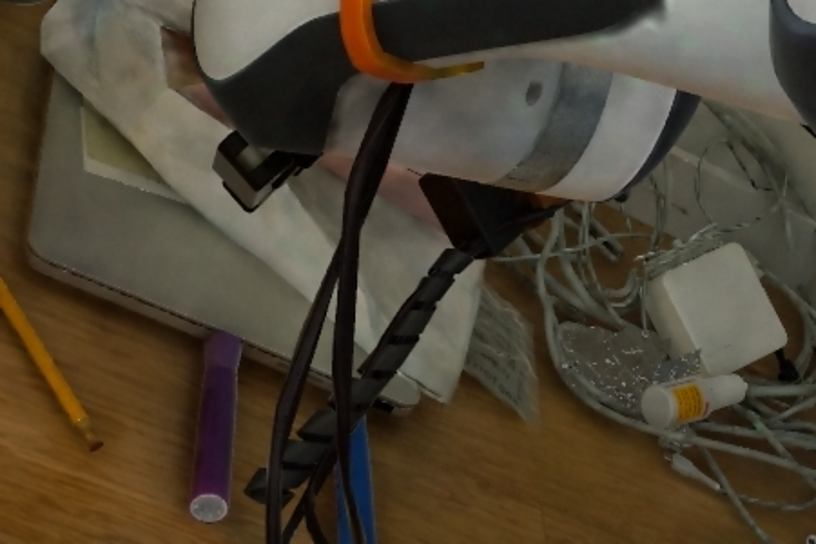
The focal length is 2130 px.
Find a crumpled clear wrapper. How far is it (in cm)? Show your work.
Position in the image: (592, 347)
Edges: (623, 405), (635, 328)
Apparent span = sqrt((635 - 623)^2 + (405 - 328)^2) = 78 px
Real span ≈ 4.7 cm
Distance from the camera = focal length * real span / apparent span = 2130 * 4.7 / 78 = 128.3 cm
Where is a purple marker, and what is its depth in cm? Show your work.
Position in the image: (220, 401)
Edges: (195, 442), (233, 445)
Apparent span = sqrt((233 - 195)^2 + (445 - 442)^2) = 38 px
Real span ≈ 1.7 cm
Distance from the camera = focal length * real span / apparent span = 2130 * 1.7 / 38 = 95.3 cm
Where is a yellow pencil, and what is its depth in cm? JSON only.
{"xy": [15, 312], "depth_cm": 98.5}
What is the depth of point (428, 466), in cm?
108.4
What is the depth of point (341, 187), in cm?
114.2
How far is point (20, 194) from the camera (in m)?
1.070
